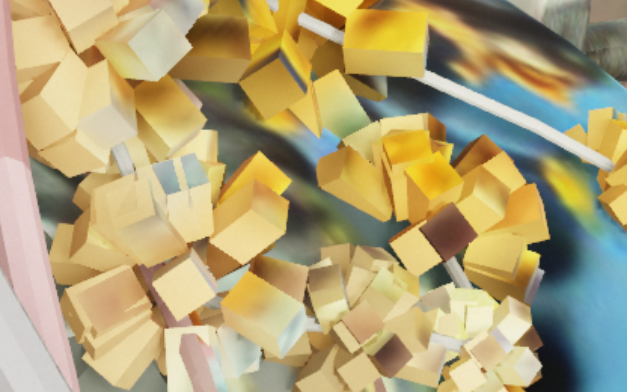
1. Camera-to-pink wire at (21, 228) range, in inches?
Around 12.3 inches
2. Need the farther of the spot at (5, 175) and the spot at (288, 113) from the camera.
The spot at (288, 113)
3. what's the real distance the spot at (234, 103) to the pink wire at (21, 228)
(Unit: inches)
Around 3.8 inches
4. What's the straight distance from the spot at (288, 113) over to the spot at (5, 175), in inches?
Around 3.9 inches
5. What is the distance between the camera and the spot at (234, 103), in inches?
Around 16.0 inches
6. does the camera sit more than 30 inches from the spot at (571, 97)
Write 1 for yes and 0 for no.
0
